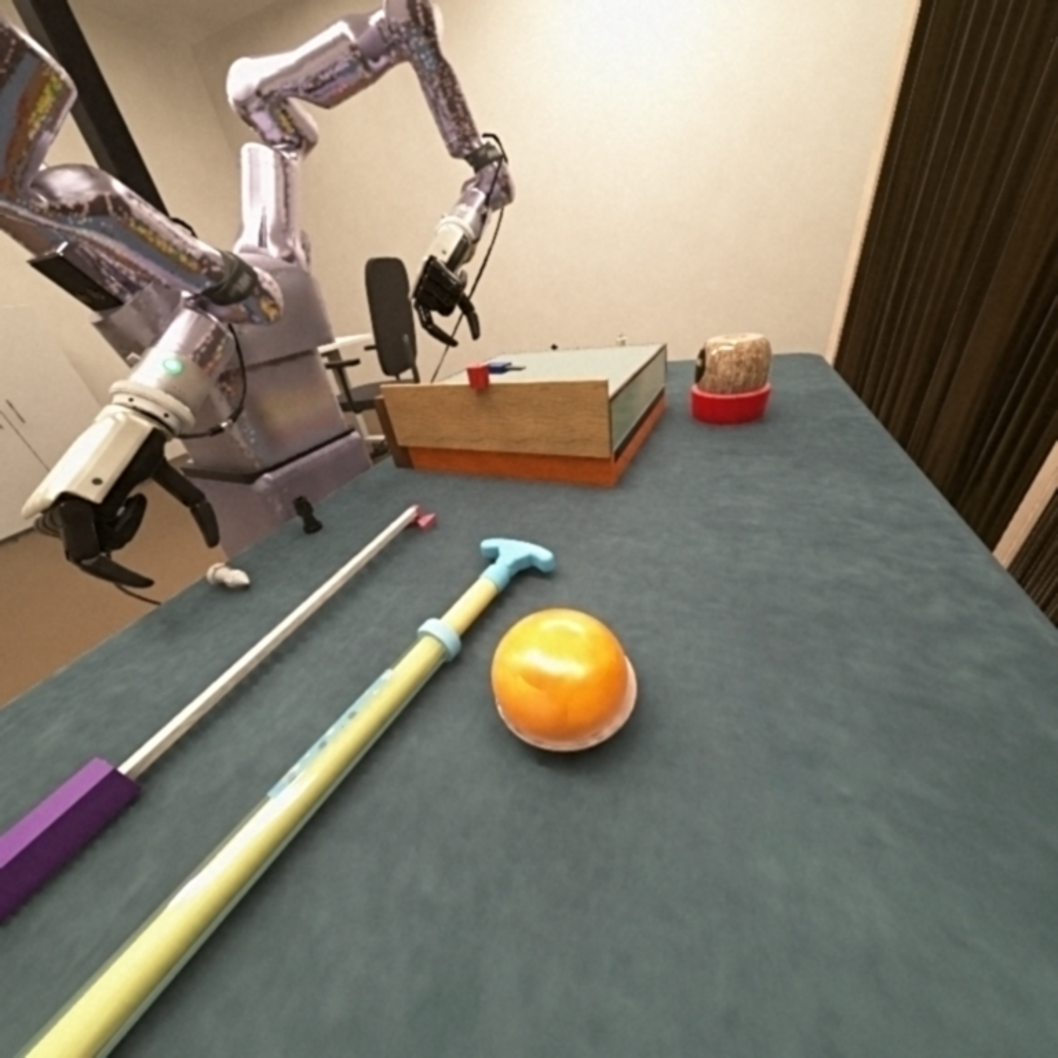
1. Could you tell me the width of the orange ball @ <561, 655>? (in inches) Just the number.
2.7
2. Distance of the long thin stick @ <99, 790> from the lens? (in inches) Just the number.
8.9
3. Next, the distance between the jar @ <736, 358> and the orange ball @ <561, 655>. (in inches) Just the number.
20.7
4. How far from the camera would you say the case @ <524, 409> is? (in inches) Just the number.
19.0
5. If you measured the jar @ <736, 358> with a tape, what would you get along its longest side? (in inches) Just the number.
5.4
